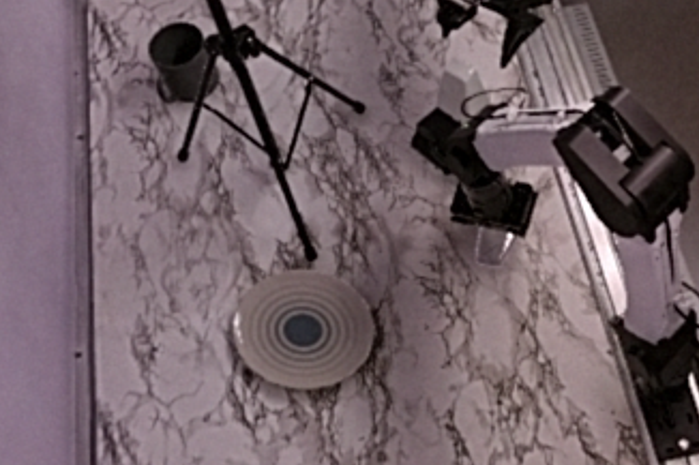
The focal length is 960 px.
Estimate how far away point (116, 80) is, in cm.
161.4
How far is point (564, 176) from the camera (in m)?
1.429
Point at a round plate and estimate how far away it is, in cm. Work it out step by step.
Position in the image: (292, 324)
Opposite edges: (231, 330), (372, 330)
Size in the image = 372 - 231 = 141 px
Real size: about 20.1 cm
Distance from the camera = focal length * real size / size in the image = 960 * 20.1 / 141 = 136.9 cm
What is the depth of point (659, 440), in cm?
120.8
